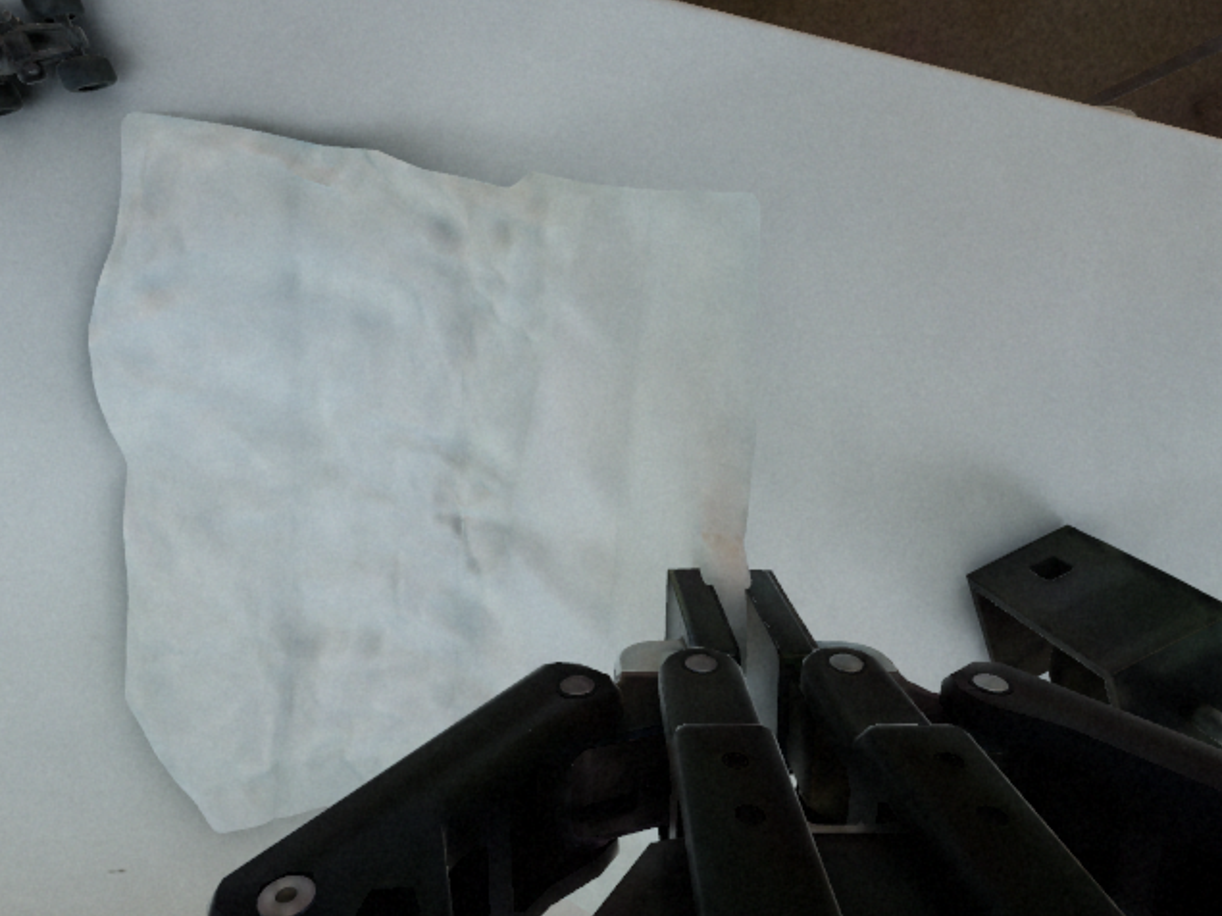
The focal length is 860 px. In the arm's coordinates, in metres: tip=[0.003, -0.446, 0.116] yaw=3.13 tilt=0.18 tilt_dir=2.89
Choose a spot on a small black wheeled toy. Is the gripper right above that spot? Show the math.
Small black wheeled toy: pixel (52, 25)
Where the gripper would land: (590, 447)
Gap right in the image ≈ -0.141 m
Gap up in the image ≈ 0.121 m
Image right, in the arm's axes = (cos(yaw), sin(yaw)) = (cos(3.13), sin(3.13)) = (-1.000, 0.012)
Image up, in the arm's axes = (-sin(yaw), cos(yaw)) = (-0.012, -1.000)
Move = gap right × image right + gap up × image up = -0.141 × (-1.000, 0.012) + 0.121 × (-0.012, -1.000) = (0.140, -0.123) m
Target = tip + move = (0.003, -0.446) + (0.140, -0.123) = (0.143, -0.569) m
Length of the move = √(0.140² + (-0.123)²) = 0.186 m
Lined up (within 0.02 m)? 0.186 ≥ 0.02, so no
